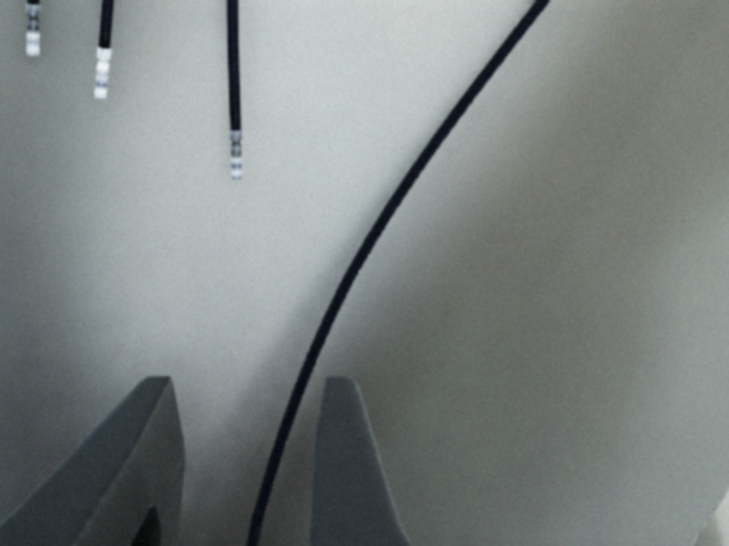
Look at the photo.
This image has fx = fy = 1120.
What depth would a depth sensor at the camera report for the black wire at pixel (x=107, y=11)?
From where the picture was taken, the black wire at pixel (x=107, y=11) is about 16.9cm away.
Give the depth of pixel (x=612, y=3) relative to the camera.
From the look of it, pixel (x=612, y=3) is 17.1cm from the camera.
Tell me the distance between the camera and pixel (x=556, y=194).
Pixel (x=556, y=194) has a depth from the camera of 17.7cm.
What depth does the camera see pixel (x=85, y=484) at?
The distance between the lens and pixel (x=85, y=484) is 10.4cm.
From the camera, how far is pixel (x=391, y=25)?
The camera is separated from pixel (x=391, y=25) by 17.2cm.
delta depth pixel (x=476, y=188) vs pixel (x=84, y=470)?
Pixel (x=476, y=188) is farther from the camera than pixel (x=84, y=470) by 7.0cm.
